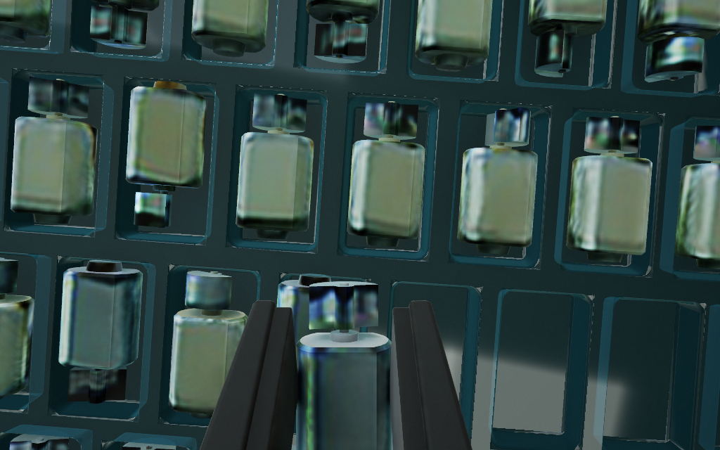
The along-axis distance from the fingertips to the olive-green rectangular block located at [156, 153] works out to 54mm.
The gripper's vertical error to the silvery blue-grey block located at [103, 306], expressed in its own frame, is 17mm down.
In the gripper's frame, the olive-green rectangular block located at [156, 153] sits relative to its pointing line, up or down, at 18mm up.
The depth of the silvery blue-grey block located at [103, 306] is 144mm.
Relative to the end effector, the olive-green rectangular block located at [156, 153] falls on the left.
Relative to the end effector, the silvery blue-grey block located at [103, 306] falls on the left.
